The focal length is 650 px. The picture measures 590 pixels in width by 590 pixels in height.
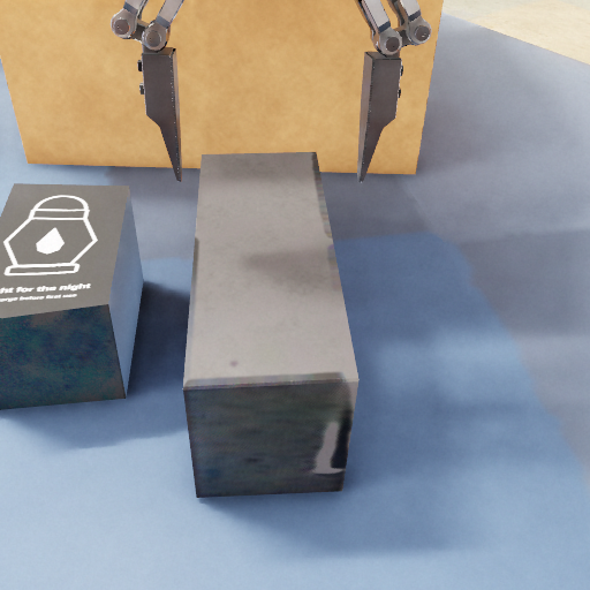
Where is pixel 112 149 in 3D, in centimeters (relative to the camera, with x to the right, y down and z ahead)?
(-15.8, -12.6, 56.5)

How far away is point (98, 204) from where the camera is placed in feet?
1.304

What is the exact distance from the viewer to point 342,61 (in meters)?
0.519

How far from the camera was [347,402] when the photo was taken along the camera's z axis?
292 millimetres

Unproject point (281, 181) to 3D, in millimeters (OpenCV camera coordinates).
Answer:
(-8, -67, 385)

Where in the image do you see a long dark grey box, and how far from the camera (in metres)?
(256, 354), 0.291 metres

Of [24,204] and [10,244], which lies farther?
[24,204]

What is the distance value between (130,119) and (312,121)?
153mm

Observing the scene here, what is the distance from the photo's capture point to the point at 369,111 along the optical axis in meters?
0.297

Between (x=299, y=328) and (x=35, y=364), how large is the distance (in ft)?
0.498

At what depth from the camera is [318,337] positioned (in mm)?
299

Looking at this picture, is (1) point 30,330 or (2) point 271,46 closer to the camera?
(1) point 30,330

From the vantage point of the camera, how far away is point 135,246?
430 mm

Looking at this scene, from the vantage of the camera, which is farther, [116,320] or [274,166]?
[274,166]

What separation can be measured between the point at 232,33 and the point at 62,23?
12.8cm

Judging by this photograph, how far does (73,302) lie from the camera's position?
0.336 meters

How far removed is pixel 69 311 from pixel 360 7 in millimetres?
203

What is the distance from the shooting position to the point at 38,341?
341 millimetres
